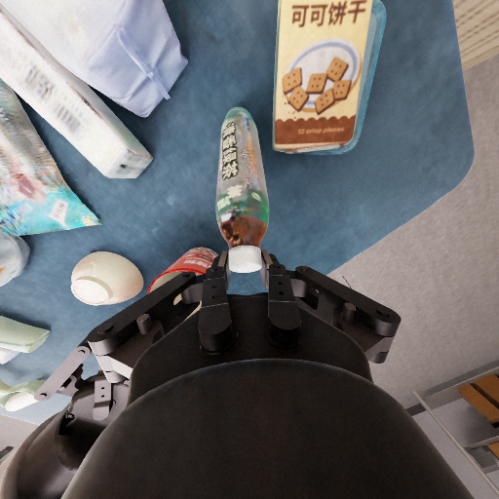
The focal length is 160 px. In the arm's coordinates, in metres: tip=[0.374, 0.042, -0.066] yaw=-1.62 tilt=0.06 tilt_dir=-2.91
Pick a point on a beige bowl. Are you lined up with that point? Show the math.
Beige bowl: at (114, 273)
Spot straight below the gripper: (244, 259)
Offset right in the image ≈ -0.242 m
Offset up in the image ≈ -0.079 m
Image right, in the arm's axes = (cos(yaw), sin(yaw)) = (cos(-1.62), sin(-1.62)) = (-0.049, -0.999)
Image up, in the arm's axes = (-sin(yaw), cos(yaw)) = (0.999, -0.049)
Move = offset right × image right + offset up × image up = -0.242 × (-0.049, -0.999) + (-0.079) × (0.999, -0.049) = (-0.067, 0.246) m
Goal = tip + move = (0.374, 0.042) + (-0.067, 0.246) = (0.307, 0.288) m
Length of the move = √((-0.067)² + 0.246²) = 0.255 m
Lined up (within 0.02 m)? 0.255 ≥ 0.02, so no
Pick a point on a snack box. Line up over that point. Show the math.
Snack box: at (310, 91)
Spot straight below the gripper: (244, 259)
Offset right in the image ≈ 0.081 m
Offset up in the image ≈ 0.161 m
Image right, in the arm's axes = (cos(yaw), sin(yaw)) = (cos(-1.62), sin(-1.62)) = (-0.049, -0.999)
Image up, in the arm's axes = (-sin(yaw), cos(yaw)) = (0.999, -0.049)
Move = offset right × image right + offset up × image up = 0.081 × (-0.049, -0.999) + 0.161 × (0.999, -0.049) = (0.157, -0.089) m
Goal = tip + move = (0.374, 0.042) + (0.157, -0.089) = (0.531, -0.047) m
Length of the move = √(0.157² + (-0.089)²) = 0.180 m
Lined up to begin with (within 0.02 m)? 0.180 ≥ 0.02, so no
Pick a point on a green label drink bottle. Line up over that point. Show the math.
Green label drink bottle: at (239, 156)
Spot straight below the gripper: (244, 259)
Offset right in the image ≈ -0.001 m
Offset up in the image ≈ 0.096 m
Image right, in the arm's axes = (cos(yaw), sin(yaw)) = (cos(-1.62), sin(-1.62)) = (-0.049, -0.999)
Image up, in the arm's axes = (-sin(yaw), cos(yaw)) = (0.999, -0.049)
Move = offset right × image right + offset up × image up = -0.001 × (-0.049, -0.999) + 0.096 × (0.999, -0.049) = (0.096, -0.004) m
Goal = tip + move = (0.374, 0.042) + (0.096, -0.004) = (0.470, 0.038) m
Length of the move = √(0.096² + (-0.004)²) = 0.096 m
Lined up to begin with (within 0.02 m)? 0.096 ≥ 0.02, so no
